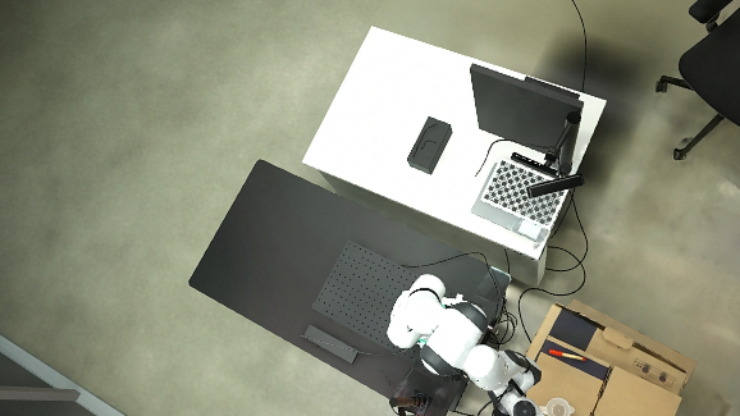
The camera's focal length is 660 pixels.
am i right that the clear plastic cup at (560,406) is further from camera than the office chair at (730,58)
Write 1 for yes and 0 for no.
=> 0
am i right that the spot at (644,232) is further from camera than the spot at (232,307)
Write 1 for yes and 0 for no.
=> 1
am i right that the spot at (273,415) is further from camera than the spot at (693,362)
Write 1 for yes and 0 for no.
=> 1
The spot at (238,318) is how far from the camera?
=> 354cm
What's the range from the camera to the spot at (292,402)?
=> 334cm
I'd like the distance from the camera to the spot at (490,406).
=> 312cm
